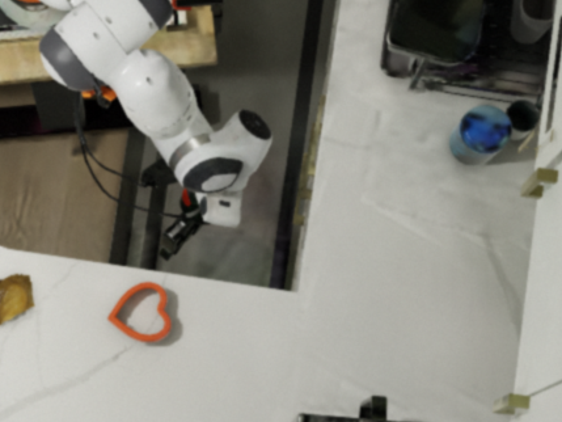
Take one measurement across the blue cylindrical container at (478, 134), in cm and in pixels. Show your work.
Actual size ≈ 8.2 cm
Edge pixels: (462, 117), (497, 153)
Size in pixels = sqrt((497 - 462)^2 + (153 - 117)^2) = 50 px
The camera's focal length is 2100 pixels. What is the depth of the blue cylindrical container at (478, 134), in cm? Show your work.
Distance = focal length * actual size / size in pixels = 2100 * 8.2 / 50 = 344.4 cm
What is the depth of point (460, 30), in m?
3.364
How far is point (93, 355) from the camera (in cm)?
350.7
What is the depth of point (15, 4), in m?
3.692
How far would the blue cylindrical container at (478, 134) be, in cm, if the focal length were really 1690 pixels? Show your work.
Distance = focal length * actual size / size in pixels = 1690 * 8.2 / 50 = 277.2 cm
